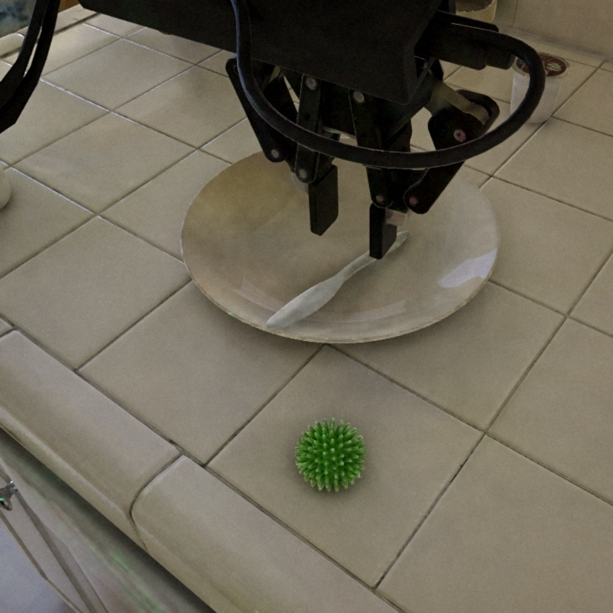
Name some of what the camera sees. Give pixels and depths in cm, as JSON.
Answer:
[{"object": "white utensil", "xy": [325, 287], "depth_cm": 43.5}, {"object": "green spiky ball", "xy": [333, 461], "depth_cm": 34.7}]

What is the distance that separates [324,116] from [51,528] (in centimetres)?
38.4

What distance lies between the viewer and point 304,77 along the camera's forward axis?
0.315 metres

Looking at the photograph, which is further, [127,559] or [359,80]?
[127,559]

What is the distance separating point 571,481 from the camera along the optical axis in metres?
0.366

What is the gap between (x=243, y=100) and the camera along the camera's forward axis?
1.157 ft

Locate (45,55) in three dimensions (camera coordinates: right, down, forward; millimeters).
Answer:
(-96, -92, 252)

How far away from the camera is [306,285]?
465mm

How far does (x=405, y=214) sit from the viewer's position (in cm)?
35.0

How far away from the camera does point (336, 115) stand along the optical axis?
328 millimetres

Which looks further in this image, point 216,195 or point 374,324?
point 216,195

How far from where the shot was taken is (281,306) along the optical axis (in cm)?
44.7

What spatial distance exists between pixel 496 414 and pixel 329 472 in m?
0.112

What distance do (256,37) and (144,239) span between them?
326 millimetres

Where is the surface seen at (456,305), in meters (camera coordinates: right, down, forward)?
(0.090, -0.001, 0.415)

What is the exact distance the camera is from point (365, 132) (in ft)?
1.035

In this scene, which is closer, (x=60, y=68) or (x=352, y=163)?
(x=352, y=163)

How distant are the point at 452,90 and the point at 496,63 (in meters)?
0.120
